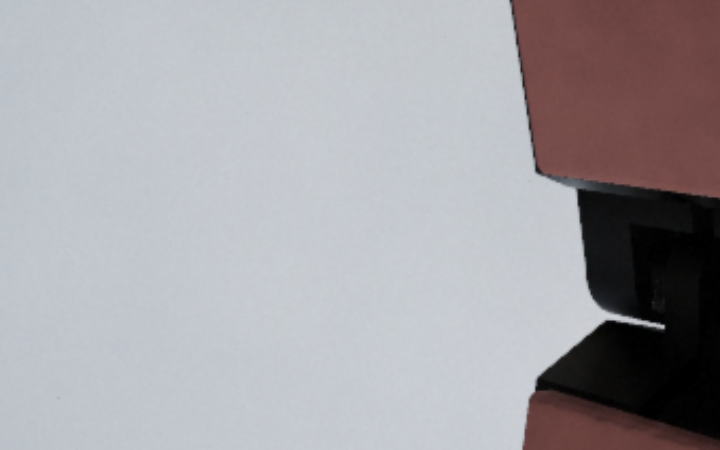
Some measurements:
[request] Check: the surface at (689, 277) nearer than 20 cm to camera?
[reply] yes
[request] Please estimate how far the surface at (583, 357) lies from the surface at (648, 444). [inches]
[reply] ~0.6 in
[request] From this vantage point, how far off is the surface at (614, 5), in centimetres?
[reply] ~9.6 cm
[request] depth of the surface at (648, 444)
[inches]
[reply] ~4.0 in
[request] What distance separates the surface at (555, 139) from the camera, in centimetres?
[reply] ~10.6 cm
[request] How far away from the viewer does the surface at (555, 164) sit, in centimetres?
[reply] ~10.7 cm
